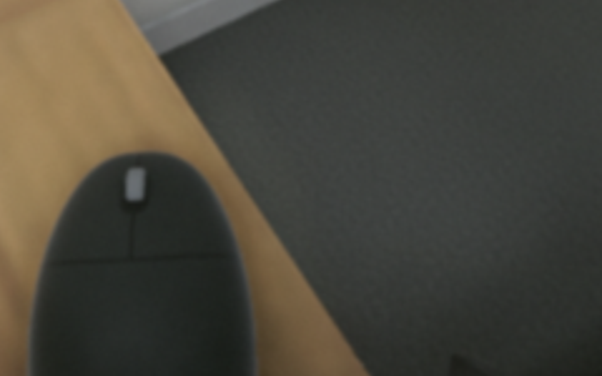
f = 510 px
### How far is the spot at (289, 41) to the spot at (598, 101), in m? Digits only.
0.627

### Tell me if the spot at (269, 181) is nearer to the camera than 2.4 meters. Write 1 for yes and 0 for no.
1

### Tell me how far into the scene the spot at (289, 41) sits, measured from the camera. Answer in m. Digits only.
1.155

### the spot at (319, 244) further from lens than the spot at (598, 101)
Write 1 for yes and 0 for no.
0

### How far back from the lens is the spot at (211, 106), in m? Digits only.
1.062

